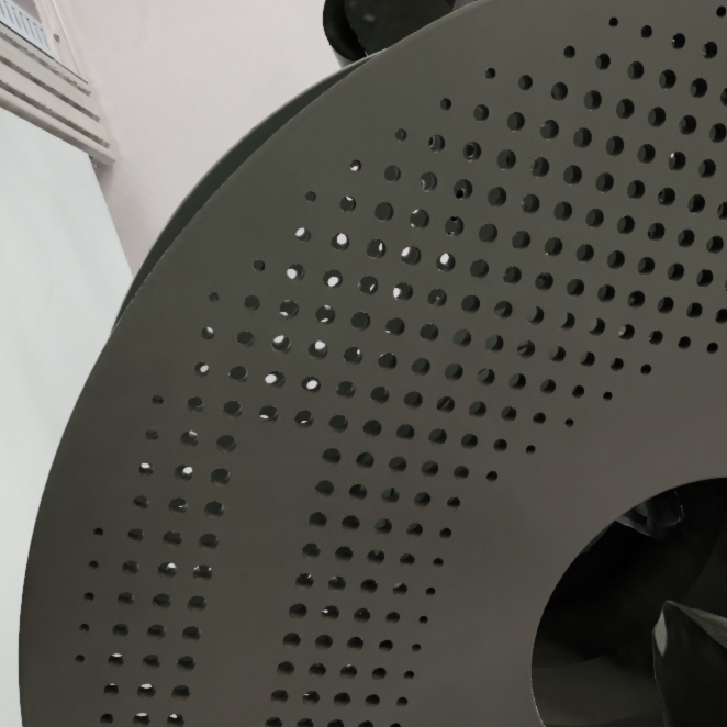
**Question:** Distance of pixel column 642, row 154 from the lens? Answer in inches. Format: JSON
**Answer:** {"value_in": 6.5}

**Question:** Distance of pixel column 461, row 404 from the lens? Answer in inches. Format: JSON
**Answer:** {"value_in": 4.0}

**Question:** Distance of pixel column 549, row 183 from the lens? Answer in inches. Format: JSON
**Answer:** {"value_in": 3.8}

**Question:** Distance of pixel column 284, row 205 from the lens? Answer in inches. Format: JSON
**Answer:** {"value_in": 3.5}

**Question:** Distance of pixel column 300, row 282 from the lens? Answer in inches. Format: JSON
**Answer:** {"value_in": 3.6}

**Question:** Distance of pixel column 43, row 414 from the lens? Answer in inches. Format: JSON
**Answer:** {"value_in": 19.0}

